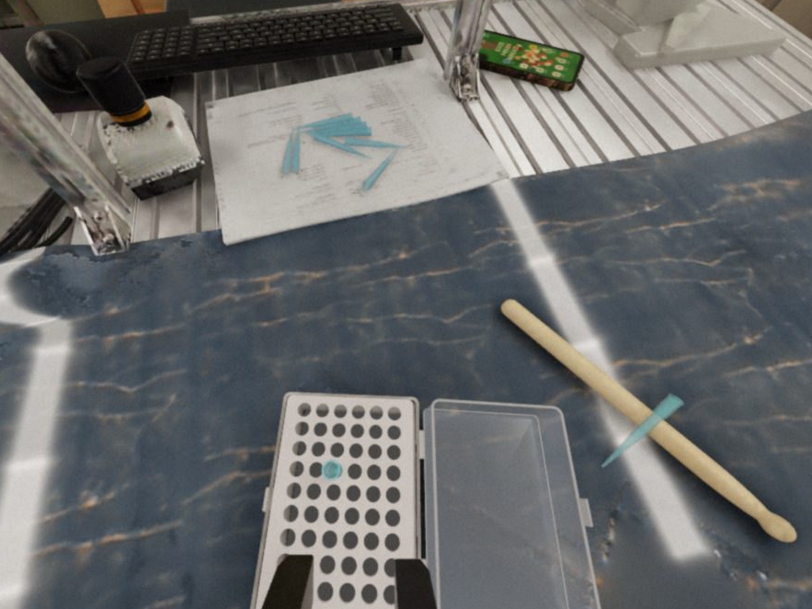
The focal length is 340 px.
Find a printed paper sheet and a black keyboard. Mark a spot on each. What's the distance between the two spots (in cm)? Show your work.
Printed paper sheet: at (269, 116), depth ≈ 39.8 cm
Black keyboard: at (270, 35), depth ≈ 42.6 cm
Offset across the image ≈ 11.9 cm
Depth offset = 42.6 − 39.8 = 2.8 cm
Distance = √(offset across the image² + depth offset²) = √(11.9² + 2.8²) = 12.2 cm
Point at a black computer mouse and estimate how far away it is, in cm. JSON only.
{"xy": [62, 57], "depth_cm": 38.0}
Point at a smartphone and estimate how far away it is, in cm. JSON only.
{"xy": [493, 45], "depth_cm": 45.3}
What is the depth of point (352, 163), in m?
0.365
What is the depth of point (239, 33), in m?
0.430
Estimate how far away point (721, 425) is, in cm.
25.1
